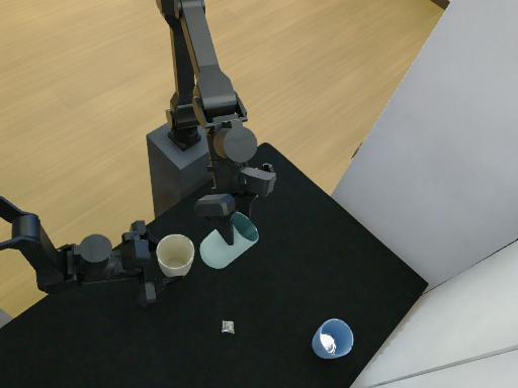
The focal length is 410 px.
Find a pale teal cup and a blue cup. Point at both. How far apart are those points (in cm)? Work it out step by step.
Pale teal cup: pixel (242, 241), depth ≈ 74.5 cm
Blue cup: pixel (334, 337), depth ≈ 98.2 cm
Offset across the image ≈ 33.3 cm
Depth offset = 98.2 - 74.5 = 23.7 cm
Distance = sqrt(offset across the image^2 + depth offset^2) = sqrt(33.3^2 + 23.7^2) = 40.9 cm
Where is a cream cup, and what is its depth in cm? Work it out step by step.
Position in the image: (178, 246)
Edge pixels: (175, 234), (175, 275)
Span in the image = 275 - 234 = 41 px
True span ≈ 8.7 cm
Depth = focal length * true span / span in the image = 410 * 8.7 / 41 = 87.0 cm
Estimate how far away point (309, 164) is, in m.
2.15
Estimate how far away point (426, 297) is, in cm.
112.9
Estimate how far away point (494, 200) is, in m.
0.85
